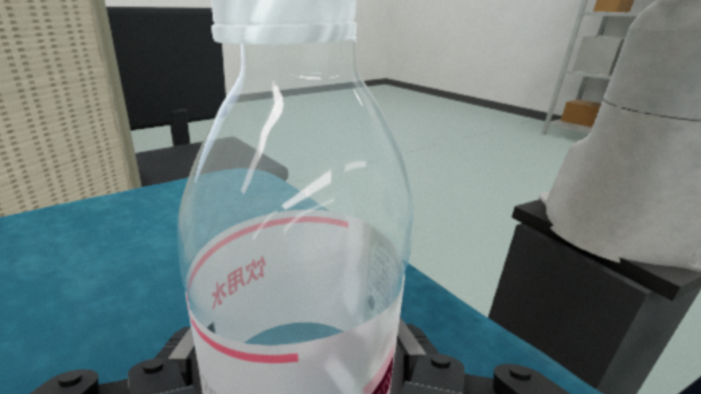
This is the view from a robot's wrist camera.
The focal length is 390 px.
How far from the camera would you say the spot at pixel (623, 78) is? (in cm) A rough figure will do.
Approximately 40 centimeters
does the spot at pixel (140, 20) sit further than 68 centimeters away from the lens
Yes
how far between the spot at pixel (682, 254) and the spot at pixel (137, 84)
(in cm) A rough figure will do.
Approximately 147 centimeters
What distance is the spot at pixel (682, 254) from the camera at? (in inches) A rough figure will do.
Approximately 16 inches
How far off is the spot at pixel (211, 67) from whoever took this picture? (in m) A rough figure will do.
Approximately 1.48 meters
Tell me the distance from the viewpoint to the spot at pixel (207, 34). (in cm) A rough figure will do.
Approximately 142 centimeters
